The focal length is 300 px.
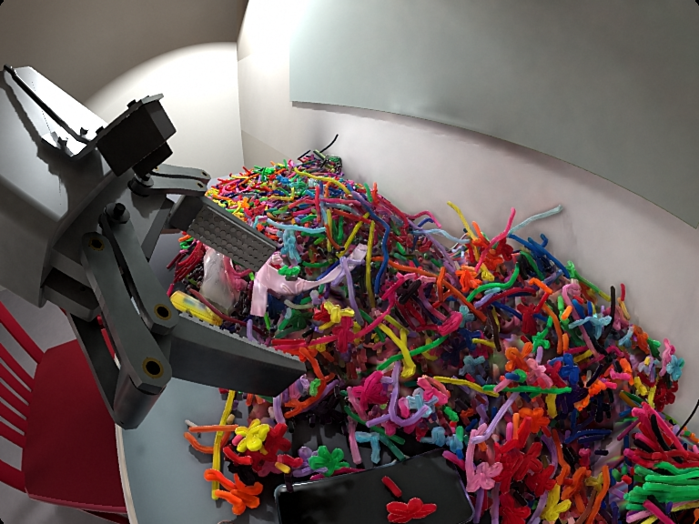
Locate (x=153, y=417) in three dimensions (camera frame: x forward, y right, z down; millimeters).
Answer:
(260, -226, 179)

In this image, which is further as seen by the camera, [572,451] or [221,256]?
[221,256]

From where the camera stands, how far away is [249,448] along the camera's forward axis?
212 millimetres

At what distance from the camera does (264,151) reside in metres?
1.570

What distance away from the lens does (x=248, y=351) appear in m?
0.099

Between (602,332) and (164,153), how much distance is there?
422 mm

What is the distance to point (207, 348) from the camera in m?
0.086

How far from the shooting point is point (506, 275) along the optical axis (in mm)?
399

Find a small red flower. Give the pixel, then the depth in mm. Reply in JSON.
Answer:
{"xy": [421, 509], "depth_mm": 172}

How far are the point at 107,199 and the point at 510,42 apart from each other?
1.640 ft

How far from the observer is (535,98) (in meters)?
0.320

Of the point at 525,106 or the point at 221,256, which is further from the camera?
the point at 221,256

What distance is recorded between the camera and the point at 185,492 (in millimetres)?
198

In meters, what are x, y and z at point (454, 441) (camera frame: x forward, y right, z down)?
(0.232, 0.098, 0.168)

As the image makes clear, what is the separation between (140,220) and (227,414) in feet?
0.818

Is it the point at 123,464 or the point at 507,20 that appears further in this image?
the point at 507,20

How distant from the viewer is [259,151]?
165.9 centimetres
